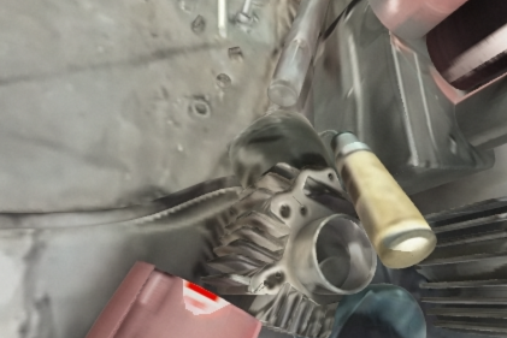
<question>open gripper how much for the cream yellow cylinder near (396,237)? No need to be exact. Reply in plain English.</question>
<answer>3 cm, roughly.</answer>
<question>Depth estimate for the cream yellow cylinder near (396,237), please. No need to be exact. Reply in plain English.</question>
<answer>That's 19 cm.</answer>
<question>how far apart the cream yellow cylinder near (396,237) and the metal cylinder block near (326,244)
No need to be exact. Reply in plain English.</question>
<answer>Roughly 6 cm in a straight line.</answer>
